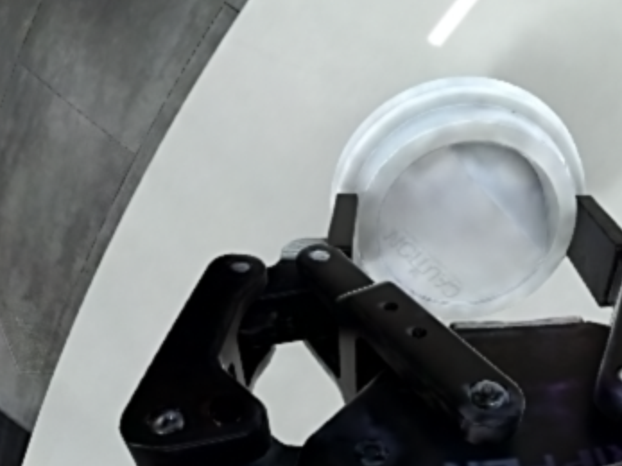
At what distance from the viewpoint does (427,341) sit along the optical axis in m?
0.080

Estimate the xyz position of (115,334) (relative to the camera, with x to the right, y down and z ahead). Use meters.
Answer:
(-0.132, 0.071, 0.307)

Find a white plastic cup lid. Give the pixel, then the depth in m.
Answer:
(457, 174), 0.141 m

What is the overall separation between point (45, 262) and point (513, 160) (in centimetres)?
160.1

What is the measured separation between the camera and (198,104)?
22.5 centimetres

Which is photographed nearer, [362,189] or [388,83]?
[362,189]

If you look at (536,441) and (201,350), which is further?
(201,350)

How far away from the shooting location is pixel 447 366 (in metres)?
0.074

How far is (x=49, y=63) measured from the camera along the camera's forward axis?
112.2 centimetres

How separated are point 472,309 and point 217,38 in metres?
1.032

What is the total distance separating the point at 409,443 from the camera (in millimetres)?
69

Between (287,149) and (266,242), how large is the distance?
5.4cm

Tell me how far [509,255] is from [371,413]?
9.8 centimetres

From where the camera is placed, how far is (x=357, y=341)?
0.095 m

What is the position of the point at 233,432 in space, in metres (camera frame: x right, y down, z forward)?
(-0.012, 0.031, 0.070)

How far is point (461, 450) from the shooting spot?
0.066 metres

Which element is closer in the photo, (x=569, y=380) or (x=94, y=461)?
(x=569, y=380)

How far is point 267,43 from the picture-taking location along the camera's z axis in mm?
207
